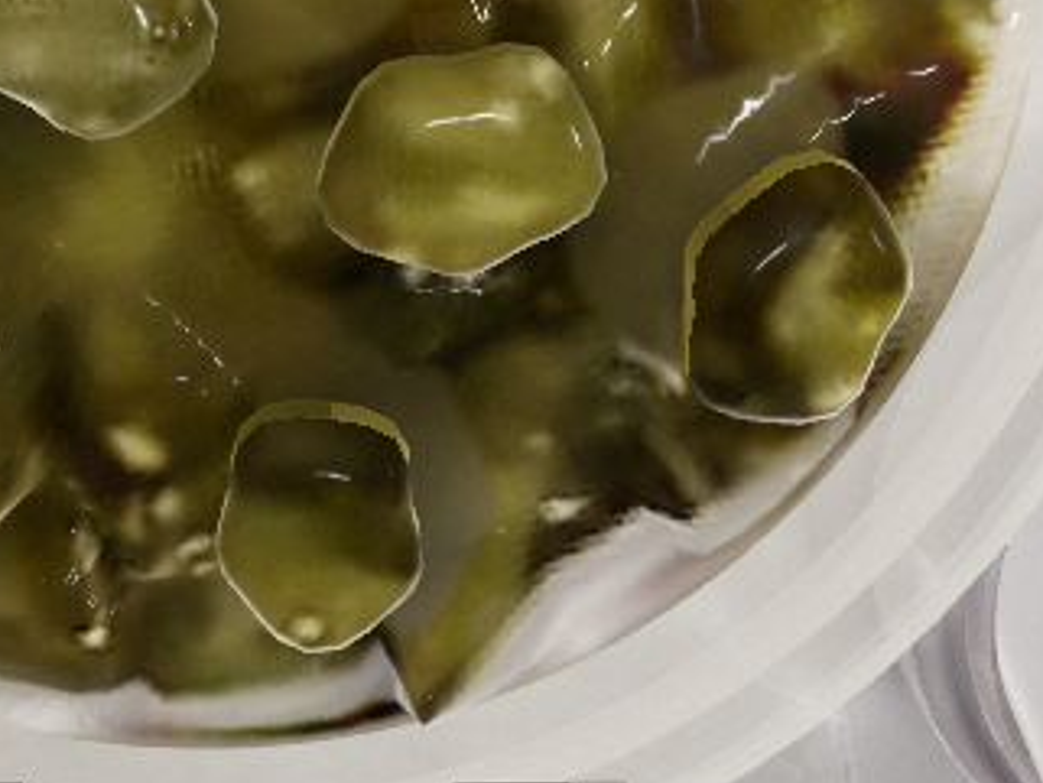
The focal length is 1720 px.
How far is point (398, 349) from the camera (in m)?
0.19
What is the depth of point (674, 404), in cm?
19.0
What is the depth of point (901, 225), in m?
0.19
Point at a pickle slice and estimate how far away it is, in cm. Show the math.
Location: (336, 576)
Edges: (318, 400), (318, 653)
Apparent size = 653 - 400 = 253 px
True size ≈ 2.9 cm
Distance = focal length × true size / apparent size = 1720 × 2.9 / 253 = 19.7 cm
